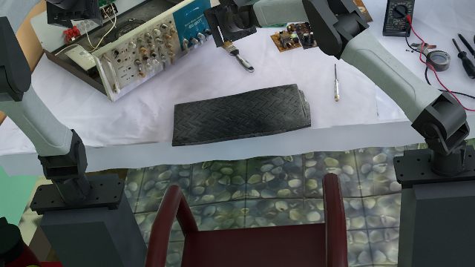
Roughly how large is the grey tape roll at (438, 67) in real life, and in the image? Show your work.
Physical span ≈ 5.7 cm
Opposite edges: (426, 61), (450, 61)
Span in the image = 450 - 426 = 24 px
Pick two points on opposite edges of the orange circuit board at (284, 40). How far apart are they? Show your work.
Physical span ≈ 6.3 cm
Opposite edges: (274, 43), (296, 37)
Span in the image = √((296 - 274)² + (43 - 37)²) = 23 px
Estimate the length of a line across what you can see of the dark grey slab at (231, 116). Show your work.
Physical span ≈ 32.5 cm
Opposite edges: (173, 126), (309, 105)
Span in the image = √((309 - 173)² + (126 - 105)²) = 138 px
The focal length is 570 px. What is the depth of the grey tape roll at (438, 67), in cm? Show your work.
Distance from the camera = focal length · physical span / span in the image = 570 · 5.7 / 24 = 135.4 cm
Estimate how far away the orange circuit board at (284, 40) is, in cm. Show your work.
Distance from the camera = focal length · physical span / span in the image = 570 · 6.3 / 23 = 156.1 cm
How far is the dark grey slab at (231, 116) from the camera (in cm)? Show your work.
Distance from the camera = focal length · physical span / span in the image = 570 · 32.5 / 138 = 134.2 cm
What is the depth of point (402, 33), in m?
1.51
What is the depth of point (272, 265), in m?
1.28
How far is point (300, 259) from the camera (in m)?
1.28
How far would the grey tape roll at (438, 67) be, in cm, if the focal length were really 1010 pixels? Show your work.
Distance from the camera = focal length · physical span / span in the image = 1010 · 5.7 / 24 = 239.9 cm
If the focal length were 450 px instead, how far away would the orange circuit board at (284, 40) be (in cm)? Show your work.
Distance from the camera = focal length · physical span / span in the image = 450 · 6.3 / 23 = 123.3 cm
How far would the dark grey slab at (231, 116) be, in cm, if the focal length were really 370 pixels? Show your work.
Distance from the camera = focal length · physical span / span in the image = 370 · 32.5 / 138 = 87.1 cm
